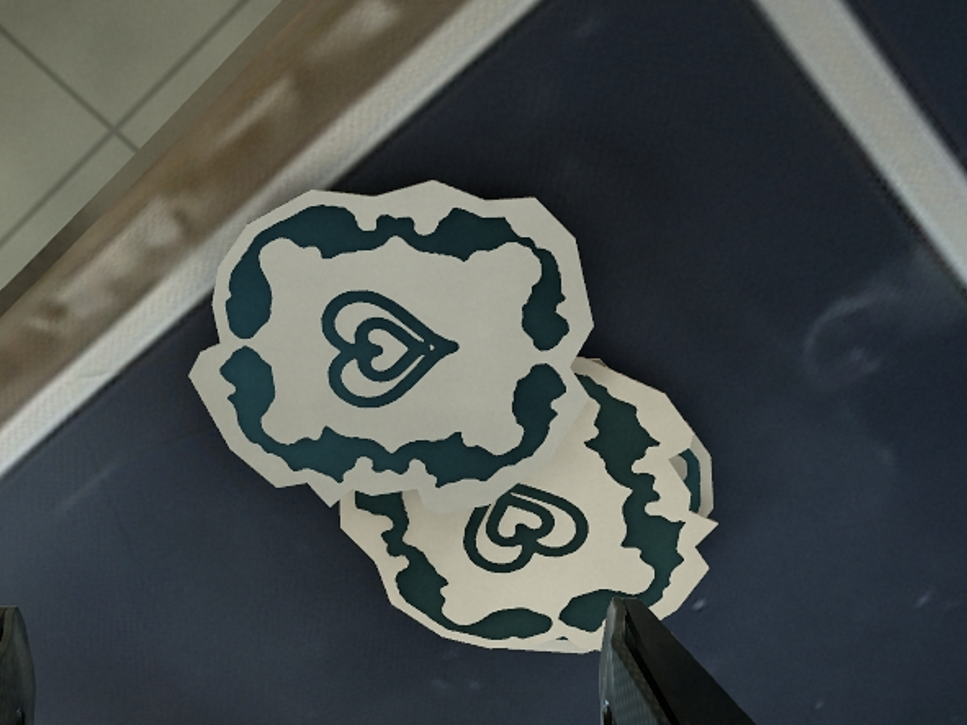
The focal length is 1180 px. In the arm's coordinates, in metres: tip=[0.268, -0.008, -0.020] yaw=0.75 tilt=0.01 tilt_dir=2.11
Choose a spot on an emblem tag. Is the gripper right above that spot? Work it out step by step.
Emblem tag: at (427, 303)
Spot straight below the gripper: (330, 431)
Offset right in the picture ≈ 0.015 m
Offset up in the picture ≈ 0.022 m
Picture right, in the arm's axes = (cos(yaw), sin(yaw)) = (cos(0.75), sin(0.75)) = (0.732, 0.682)
Picture up, in the arm's axes = (-sin(yaw), cos(yaw)) = (-0.682, 0.732)
Move = offset right × picture right + offset up × picture up = 0.015 × (0.732, 0.682) + 0.022 × (-0.682, 0.732) = (-0.004, 0.026) m
New position = tip + move = (0.268, -0.008) + (-0.004, 0.026) = (0.264, 0.018) m
Distance to move = √((-0.004)² + 0.026²) = 0.026 m
Lined up (within 0.02 m)? 0.026 ≥ 0.02, so no
